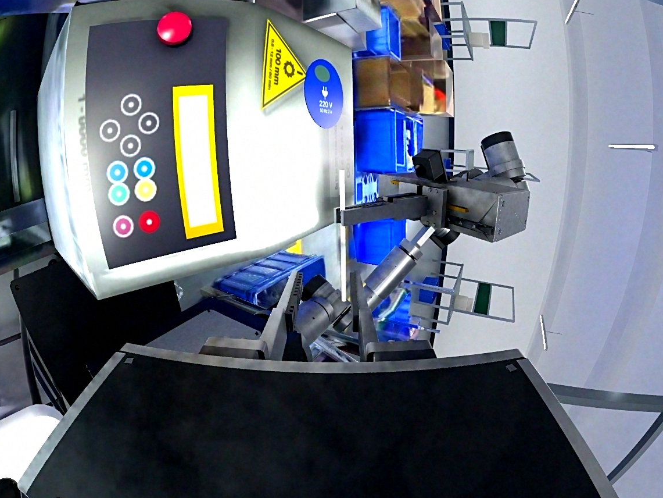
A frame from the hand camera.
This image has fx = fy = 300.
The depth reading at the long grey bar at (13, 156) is 196 millimetres.
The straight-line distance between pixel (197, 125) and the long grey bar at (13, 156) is 297 millimetres.
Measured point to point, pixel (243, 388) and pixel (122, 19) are 211 millimetres apart.
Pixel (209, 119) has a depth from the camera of 169 millimetres.
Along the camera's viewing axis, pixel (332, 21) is 202 millimetres out.
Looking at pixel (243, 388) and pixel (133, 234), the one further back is pixel (133, 234).
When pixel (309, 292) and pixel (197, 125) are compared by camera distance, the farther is pixel (309, 292).
